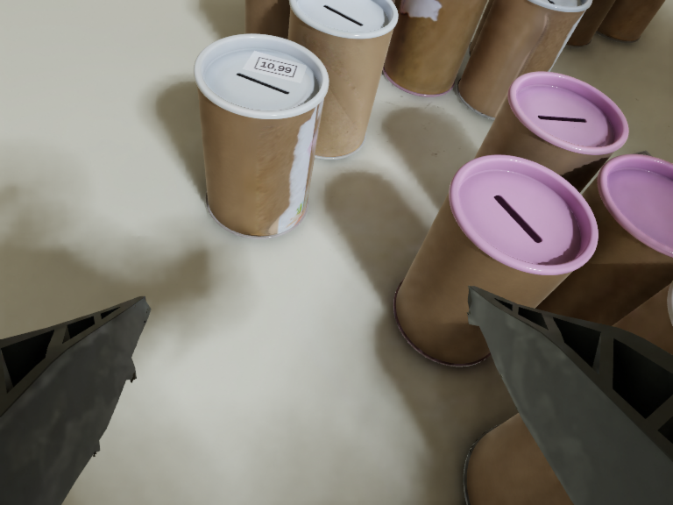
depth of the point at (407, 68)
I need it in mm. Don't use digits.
Four hundred twenty-nine millimetres

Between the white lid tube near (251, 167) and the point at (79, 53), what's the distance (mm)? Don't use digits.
Two hundred fifty millimetres

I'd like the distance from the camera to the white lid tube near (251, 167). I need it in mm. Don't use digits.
Two hundred sixty-seven millimetres

